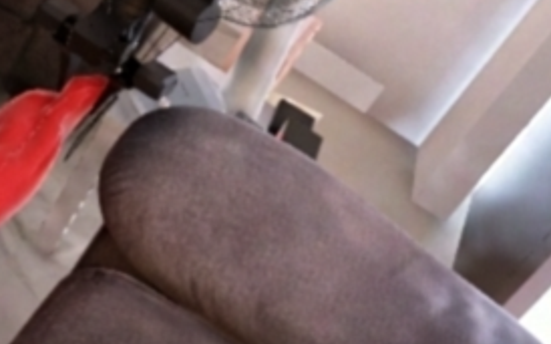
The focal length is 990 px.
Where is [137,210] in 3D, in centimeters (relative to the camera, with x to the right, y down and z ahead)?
(-15.5, 4.3, 111.0)

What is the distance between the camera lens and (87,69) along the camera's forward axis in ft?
6.085

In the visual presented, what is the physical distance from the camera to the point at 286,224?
3.775 feet

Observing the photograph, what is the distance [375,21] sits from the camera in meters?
2.815

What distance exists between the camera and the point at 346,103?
2.927m

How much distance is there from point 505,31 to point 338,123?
1.735 feet

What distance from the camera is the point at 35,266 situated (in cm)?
171.9

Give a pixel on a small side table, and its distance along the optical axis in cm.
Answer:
[95, 149], 163.1 cm

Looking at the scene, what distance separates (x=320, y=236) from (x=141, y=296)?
21.8 cm

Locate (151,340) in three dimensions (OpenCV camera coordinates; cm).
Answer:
(-13.2, 18.0, 106.3)

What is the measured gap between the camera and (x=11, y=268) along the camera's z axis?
1684 millimetres

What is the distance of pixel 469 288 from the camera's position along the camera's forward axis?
4.179ft

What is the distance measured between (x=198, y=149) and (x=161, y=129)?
59 millimetres

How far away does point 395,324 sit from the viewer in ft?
3.771
